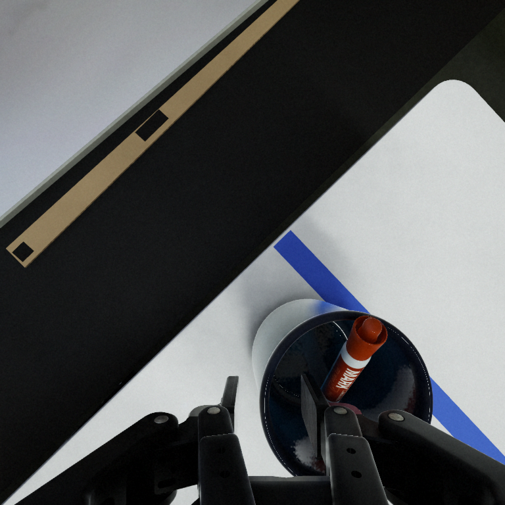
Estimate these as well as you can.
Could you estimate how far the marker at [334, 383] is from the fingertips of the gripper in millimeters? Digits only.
65
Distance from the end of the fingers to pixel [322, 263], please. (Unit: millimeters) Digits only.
134
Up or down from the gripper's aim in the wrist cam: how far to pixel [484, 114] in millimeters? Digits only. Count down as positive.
-220
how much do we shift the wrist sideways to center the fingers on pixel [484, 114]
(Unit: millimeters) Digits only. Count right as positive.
220
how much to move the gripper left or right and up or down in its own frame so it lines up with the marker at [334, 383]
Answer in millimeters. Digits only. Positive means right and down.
47, 12
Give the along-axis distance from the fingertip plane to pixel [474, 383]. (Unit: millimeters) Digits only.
111
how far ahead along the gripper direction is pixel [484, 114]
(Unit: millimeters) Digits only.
113
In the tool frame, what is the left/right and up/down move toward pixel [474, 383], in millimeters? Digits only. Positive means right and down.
197, 39
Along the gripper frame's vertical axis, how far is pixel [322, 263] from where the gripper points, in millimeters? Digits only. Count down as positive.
-72
